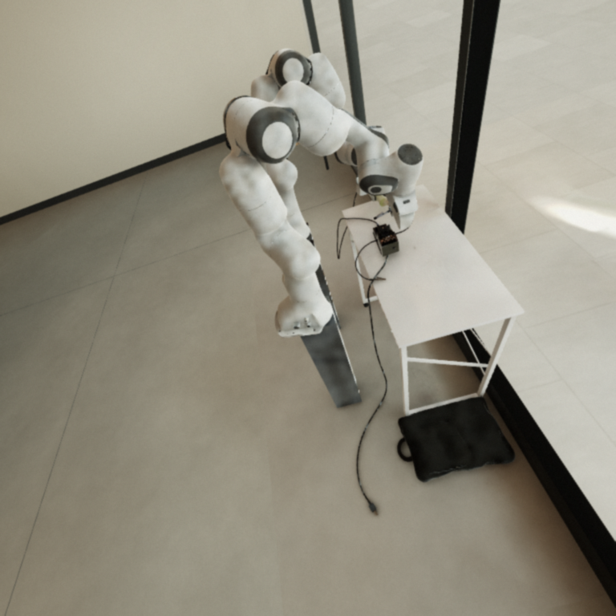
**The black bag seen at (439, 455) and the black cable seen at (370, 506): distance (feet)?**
approx. 1.2 ft

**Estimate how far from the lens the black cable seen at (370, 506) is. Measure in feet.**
approx. 4.6 ft

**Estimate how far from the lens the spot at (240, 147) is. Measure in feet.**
approx. 2.3 ft

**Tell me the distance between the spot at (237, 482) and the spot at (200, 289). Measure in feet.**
approx. 5.1 ft

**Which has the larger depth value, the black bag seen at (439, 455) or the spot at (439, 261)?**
the black bag seen at (439, 455)

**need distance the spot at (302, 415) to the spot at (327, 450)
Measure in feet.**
approx. 0.8 ft

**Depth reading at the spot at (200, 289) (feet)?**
approx. 8.7 ft

